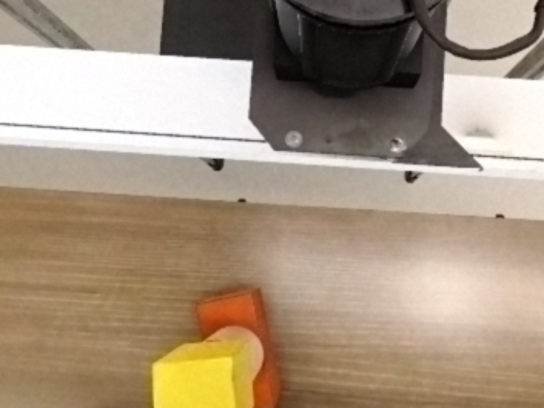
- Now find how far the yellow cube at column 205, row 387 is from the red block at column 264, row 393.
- 2.6 in
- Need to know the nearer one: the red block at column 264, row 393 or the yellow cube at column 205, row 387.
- the yellow cube
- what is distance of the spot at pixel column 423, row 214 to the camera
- 8.4 in
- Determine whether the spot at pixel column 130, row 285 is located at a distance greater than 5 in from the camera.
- yes
